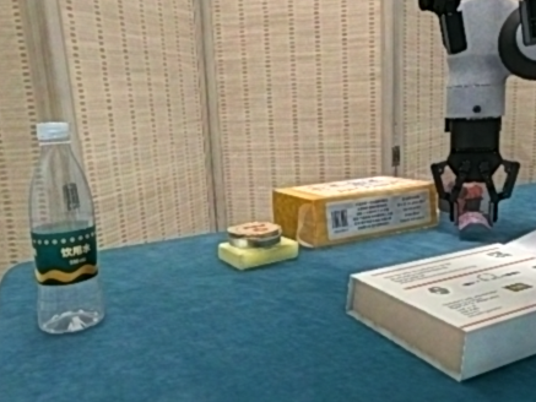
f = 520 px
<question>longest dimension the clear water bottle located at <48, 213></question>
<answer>The true length of the clear water bottle located at <48, 213>, not its pixel size, is 18.8 cm.</answer>
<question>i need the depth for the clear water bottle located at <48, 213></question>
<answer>The clear water bottle located at <48, 213> has a depth from the camera of 49.5 cm.</answer>
